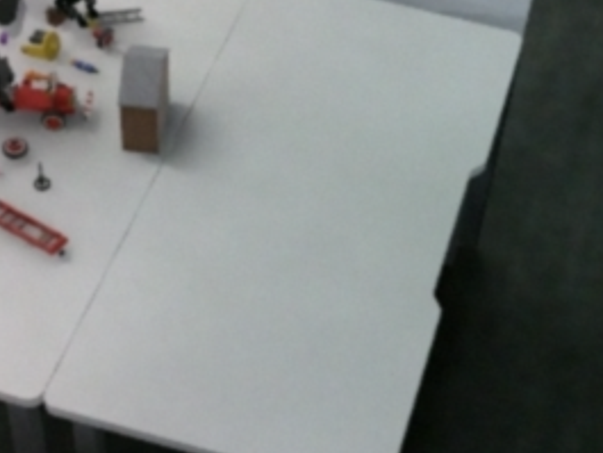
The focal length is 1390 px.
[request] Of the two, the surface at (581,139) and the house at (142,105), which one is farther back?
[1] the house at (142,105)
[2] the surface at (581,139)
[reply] 2
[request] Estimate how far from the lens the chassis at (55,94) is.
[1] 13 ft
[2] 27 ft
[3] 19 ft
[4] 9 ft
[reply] 4
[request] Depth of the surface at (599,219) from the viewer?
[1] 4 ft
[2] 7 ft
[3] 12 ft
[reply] 3
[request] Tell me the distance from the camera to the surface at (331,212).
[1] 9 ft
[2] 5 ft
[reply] 1
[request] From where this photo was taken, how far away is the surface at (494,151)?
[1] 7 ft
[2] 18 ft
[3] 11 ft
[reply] 3
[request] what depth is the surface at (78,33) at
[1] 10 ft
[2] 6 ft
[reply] 1
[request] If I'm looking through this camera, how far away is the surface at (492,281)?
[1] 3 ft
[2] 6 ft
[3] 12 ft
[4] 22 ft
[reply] 3
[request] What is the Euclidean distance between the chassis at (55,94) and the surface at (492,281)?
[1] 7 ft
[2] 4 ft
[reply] 2
